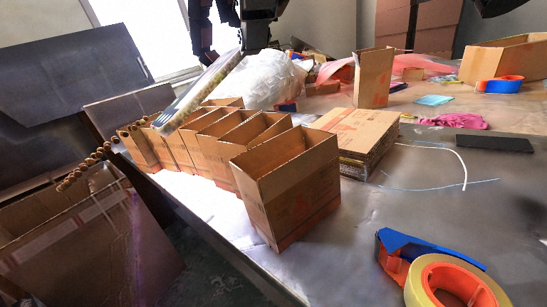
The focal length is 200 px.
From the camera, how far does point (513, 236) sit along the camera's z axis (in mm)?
384

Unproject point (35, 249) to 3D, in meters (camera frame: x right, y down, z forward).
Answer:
(-0.878, 0.357, 0.758)

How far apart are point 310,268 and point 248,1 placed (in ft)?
1.443

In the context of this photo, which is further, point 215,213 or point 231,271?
point 231,271

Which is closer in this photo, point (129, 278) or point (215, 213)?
point (215, 213)

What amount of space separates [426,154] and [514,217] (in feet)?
0.851

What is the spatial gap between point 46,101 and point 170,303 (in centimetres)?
127.3

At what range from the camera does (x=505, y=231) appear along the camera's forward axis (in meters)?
0.395

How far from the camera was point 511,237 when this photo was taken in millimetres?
384

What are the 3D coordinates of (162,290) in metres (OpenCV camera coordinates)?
(-0.660, 0.811, 1.213)

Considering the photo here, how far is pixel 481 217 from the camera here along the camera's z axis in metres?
0.429

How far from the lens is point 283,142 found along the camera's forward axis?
498 mm

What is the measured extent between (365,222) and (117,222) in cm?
109.3

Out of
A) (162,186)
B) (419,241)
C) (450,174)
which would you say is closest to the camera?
(419,241)

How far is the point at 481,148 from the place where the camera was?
61.2 centimetres

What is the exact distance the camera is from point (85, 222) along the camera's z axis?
0.872 meters

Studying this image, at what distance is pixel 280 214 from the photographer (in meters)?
0.403
